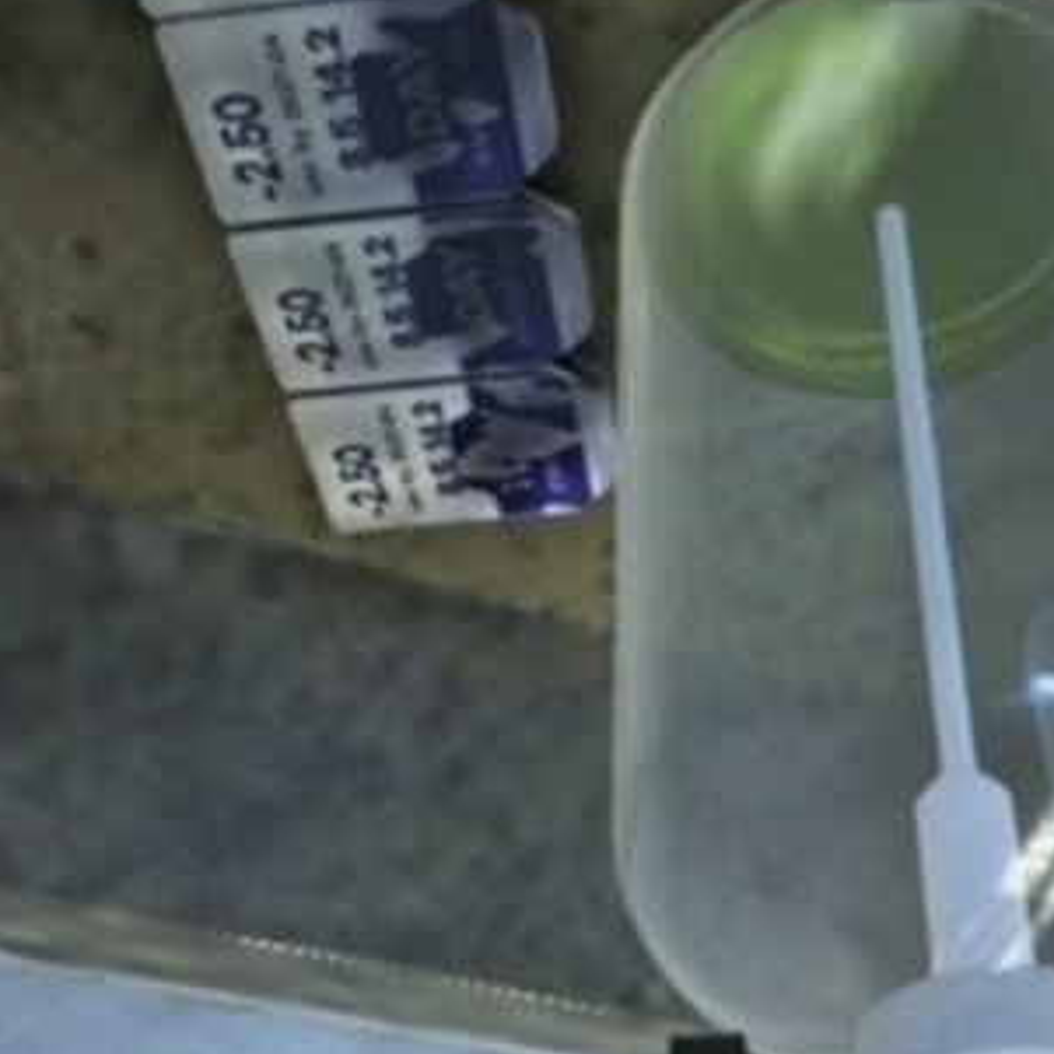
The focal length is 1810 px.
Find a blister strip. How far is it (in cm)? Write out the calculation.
Position in the image: (425, 330)
Endpoints: (227, 246), (531, 173)
Apparent size = √((531 − 227)² + (246 − 173)²) = 313 px
True size ≈ 4.3 cm
Distance from the camera = focal length × true size / apparent size = 1810 × 4.3 / 313 = 24.9 cm
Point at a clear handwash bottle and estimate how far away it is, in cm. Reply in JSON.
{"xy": [821, 495], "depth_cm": 17.1}
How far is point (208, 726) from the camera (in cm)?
28.2
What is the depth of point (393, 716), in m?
0.30
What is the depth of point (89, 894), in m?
0.26
